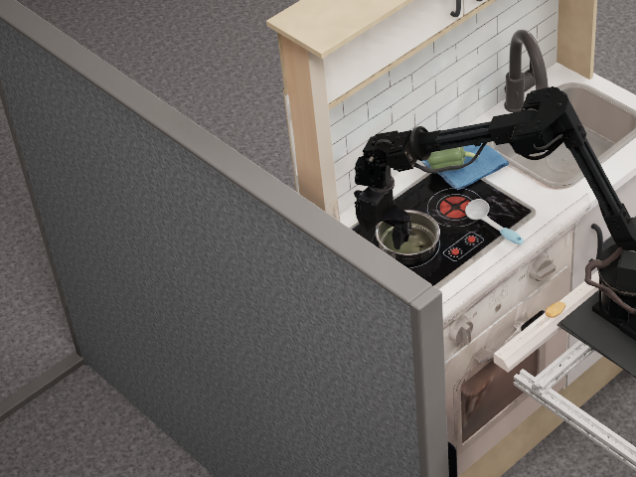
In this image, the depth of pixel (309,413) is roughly 2.3 m.
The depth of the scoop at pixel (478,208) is 2.4 m.
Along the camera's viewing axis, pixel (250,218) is 2.1 m out.
